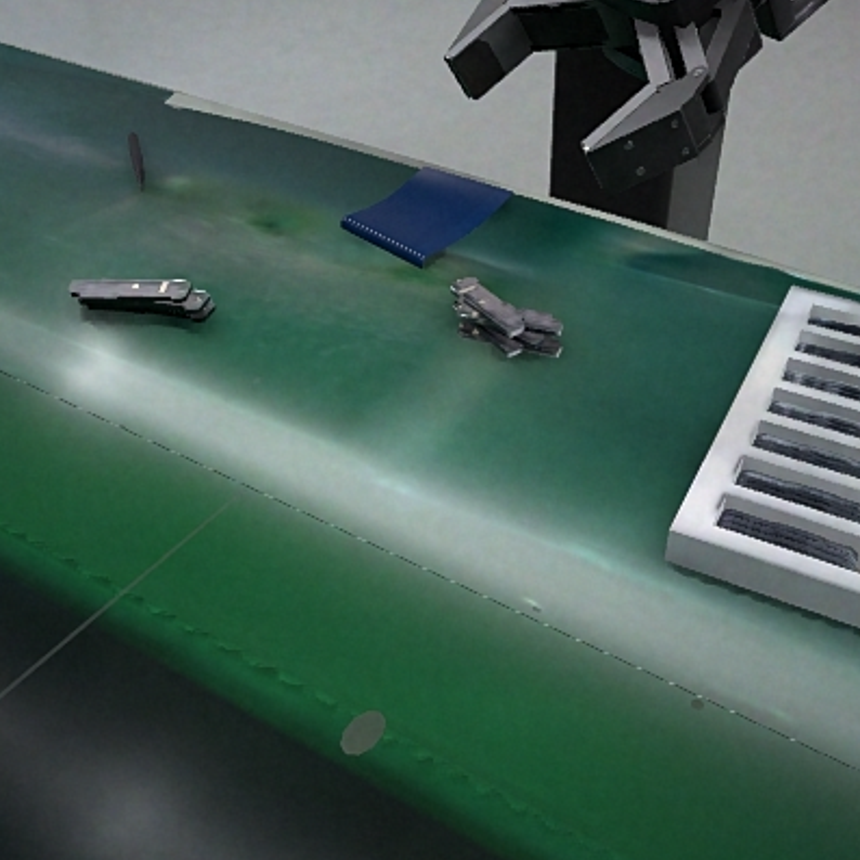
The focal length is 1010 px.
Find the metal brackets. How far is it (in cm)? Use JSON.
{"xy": [131, 289], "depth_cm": 65.7}
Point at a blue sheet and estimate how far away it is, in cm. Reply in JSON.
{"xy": [447, 206], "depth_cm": 80.8}
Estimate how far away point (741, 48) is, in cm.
41.6
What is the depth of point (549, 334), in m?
0.645
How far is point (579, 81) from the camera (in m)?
1.070
